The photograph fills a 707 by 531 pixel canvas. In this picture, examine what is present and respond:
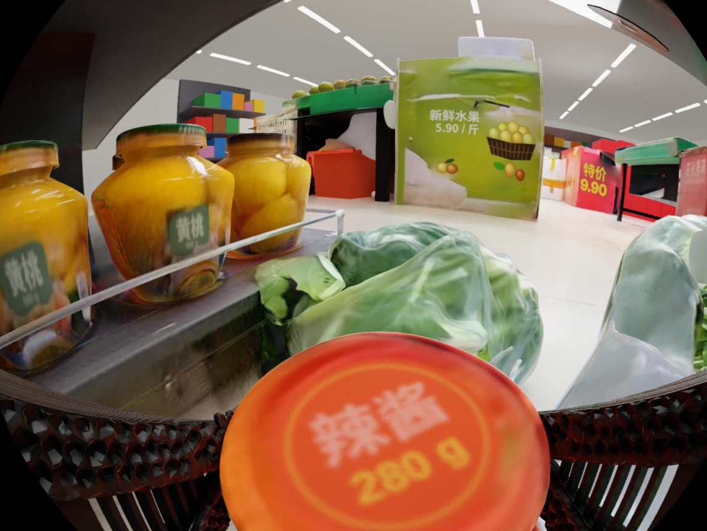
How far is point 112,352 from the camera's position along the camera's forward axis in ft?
0.388

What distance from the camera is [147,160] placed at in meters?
0.151

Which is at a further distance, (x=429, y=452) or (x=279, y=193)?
(x=279, y=193)

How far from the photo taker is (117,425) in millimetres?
26

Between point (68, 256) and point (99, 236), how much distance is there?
54.3 cm

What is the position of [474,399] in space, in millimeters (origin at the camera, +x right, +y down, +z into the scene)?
(33, 38, 65)

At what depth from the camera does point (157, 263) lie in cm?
15.9

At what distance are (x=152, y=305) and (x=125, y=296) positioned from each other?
0.047 meters

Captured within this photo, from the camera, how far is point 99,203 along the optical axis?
13.1 cm

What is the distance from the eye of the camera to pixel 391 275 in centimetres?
19.2

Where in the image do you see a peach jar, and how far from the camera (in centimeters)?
(147, 204), 14.0 centimeters

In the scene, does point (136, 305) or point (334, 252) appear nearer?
point (136, 305)

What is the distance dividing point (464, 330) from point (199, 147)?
242mm

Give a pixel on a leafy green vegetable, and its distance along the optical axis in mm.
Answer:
(306, 274), 246 mm

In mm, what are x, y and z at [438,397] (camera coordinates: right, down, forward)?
(23, 37, 68)

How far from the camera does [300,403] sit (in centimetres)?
6.8

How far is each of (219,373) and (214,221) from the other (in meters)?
0.122

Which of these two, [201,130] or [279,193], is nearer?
[201,130]

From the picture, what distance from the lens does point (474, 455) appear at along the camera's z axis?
0.048 meters
